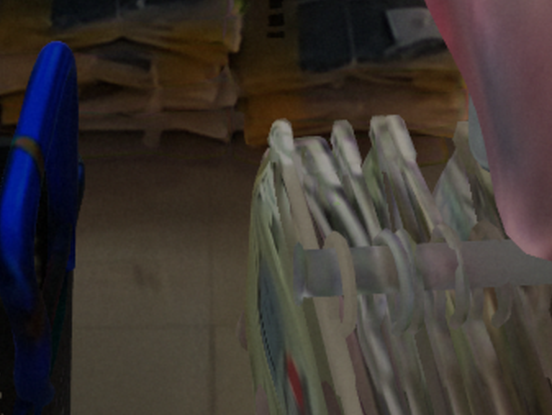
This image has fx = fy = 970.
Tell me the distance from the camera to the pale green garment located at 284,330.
About 19.7 inches from the camera.
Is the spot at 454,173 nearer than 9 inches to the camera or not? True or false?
false
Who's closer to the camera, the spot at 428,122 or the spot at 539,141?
Pretty sure it's the spot at 539,141.
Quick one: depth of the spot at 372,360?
Roughly 16.8 inches from the viewpoint.
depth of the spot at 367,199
That's 19.3 inches.
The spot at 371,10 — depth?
It's roughly 67.9 inches from the lens.
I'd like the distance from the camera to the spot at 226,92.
Roughly 67.1 inches from the viewpoint.
